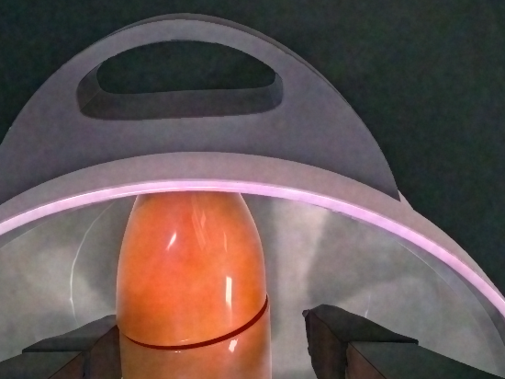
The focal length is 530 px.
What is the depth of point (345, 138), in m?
0.074
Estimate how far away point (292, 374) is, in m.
0.148
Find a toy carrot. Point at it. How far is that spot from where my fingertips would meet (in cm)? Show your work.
Where the fingertips would meet: at (219, 321), depth ≈ 13.2 cm
Toy carrot: at (184, 258), depth ≈ 10.0 cm
Ahead = object depth - fingertip depth = 10.0 - 13.2 = -3.2 cm
Right of the fingertips ≈ -0.5 cm
Down from the fingertips ≈ -2.0 cm
Straight-line distance = √(ahead² + right² + down²) = √((-3.2)² + (-0.5)² + (-2.0)²) = 3.8 cm
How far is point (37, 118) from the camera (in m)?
0.073
